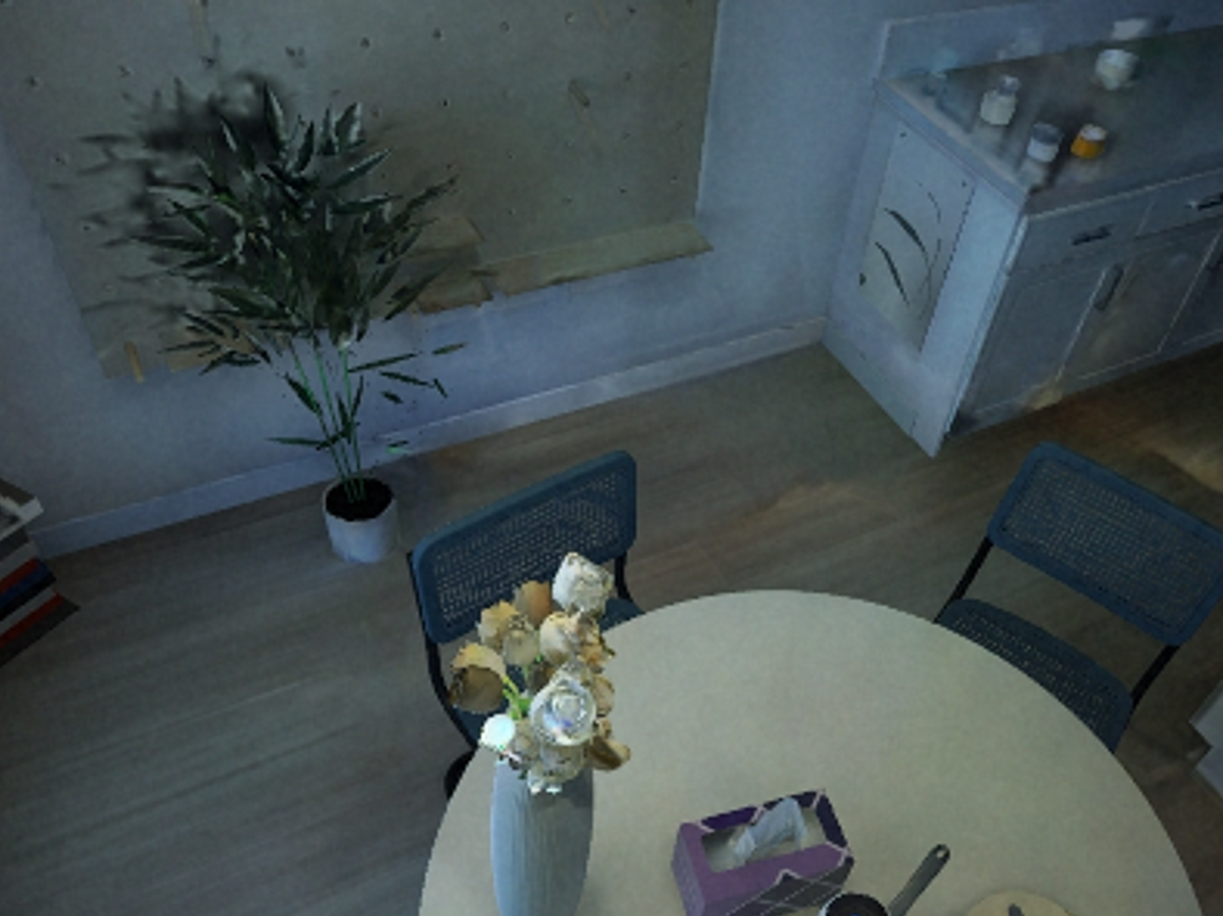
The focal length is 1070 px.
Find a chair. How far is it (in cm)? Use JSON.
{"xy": [1125, 709], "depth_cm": 221.4}
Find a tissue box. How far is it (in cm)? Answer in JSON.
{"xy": [724, 895], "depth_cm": 138.9}
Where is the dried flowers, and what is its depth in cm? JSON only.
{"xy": [516, 634], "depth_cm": 103.5}
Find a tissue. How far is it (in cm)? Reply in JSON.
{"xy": [783, 821], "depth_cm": 145.6}
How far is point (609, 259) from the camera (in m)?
2.782
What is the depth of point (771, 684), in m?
1.773
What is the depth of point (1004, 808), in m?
1.670
